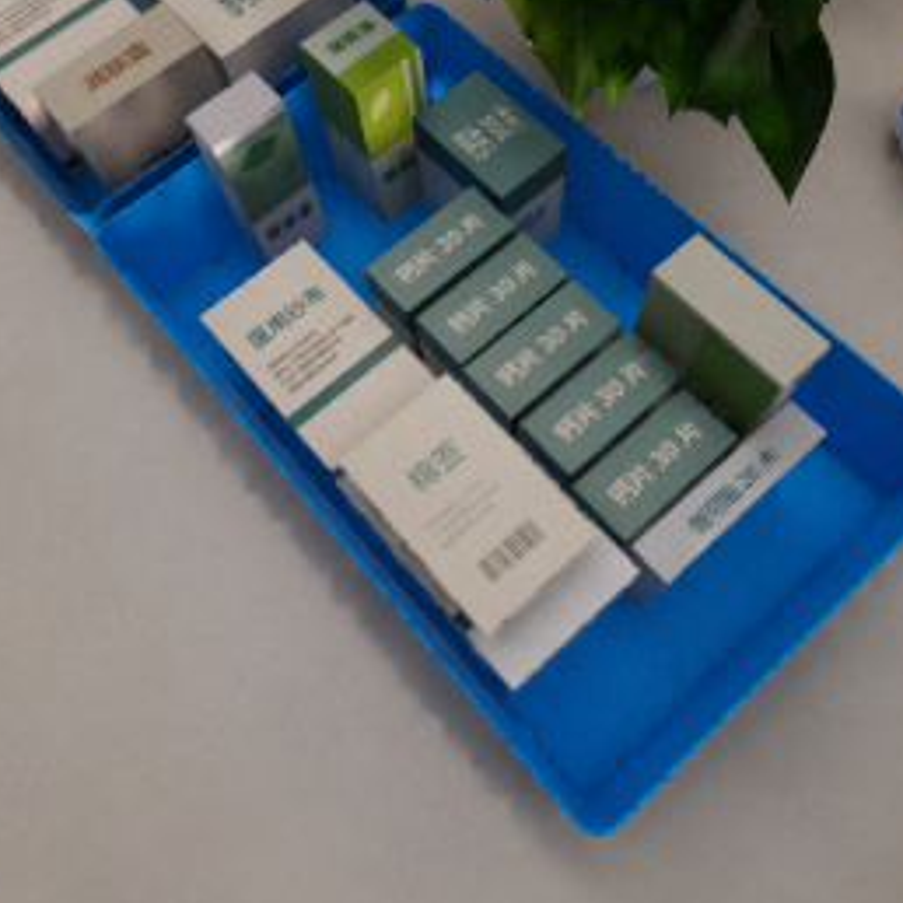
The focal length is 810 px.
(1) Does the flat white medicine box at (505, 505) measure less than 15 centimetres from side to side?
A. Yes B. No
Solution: A
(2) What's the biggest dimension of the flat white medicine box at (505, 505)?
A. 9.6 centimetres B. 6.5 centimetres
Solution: A
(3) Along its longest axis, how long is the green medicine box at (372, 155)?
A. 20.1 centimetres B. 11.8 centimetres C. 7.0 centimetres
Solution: B
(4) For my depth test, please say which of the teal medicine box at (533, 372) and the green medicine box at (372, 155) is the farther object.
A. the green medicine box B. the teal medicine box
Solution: A
